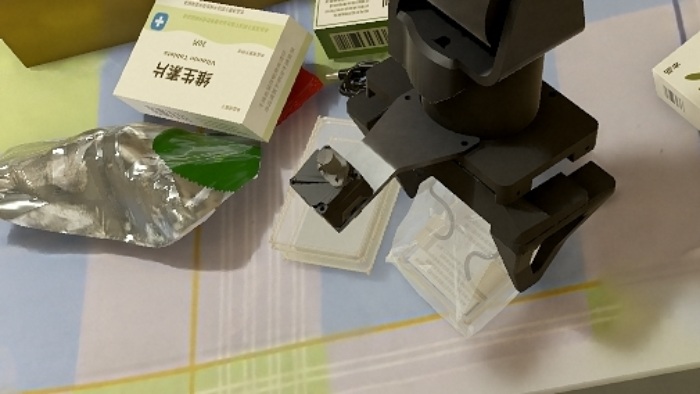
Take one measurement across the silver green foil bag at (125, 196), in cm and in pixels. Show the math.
True span ≈ 6.9 cm
Opposite edges: (120, 239), (136, 122)
Apparent span = √((136 − 120)² + (239 − 122)²) = 118 px
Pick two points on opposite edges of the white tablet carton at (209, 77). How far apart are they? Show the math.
True span ≈ 7.4 cm
Opposite edges: (198, 126), (227, 5)
Apparent span = √((227 − 198)² + (126 − 5)²) = 124 px
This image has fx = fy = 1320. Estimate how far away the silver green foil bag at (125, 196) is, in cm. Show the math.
Depth = focal length × true span / apparent span = 1320 × 6.9 / 118 = 77.2 cm
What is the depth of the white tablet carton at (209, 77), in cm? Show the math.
Depth = focal length × true span / apparent span = 1320 × 7.4 / 124 = 78.8 cm
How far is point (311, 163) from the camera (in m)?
0.59
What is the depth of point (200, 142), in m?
0.78
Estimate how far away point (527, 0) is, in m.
0.54
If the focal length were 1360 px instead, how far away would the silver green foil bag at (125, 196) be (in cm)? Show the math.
Depth = focal length × true span / apparent span = 1360 × 6.9 / 118 = 79.5 cm
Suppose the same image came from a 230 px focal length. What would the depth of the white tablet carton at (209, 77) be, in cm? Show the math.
Depth = focal length × true span / apparent span = 230 × 7.4 / 124 = 13.7 cm
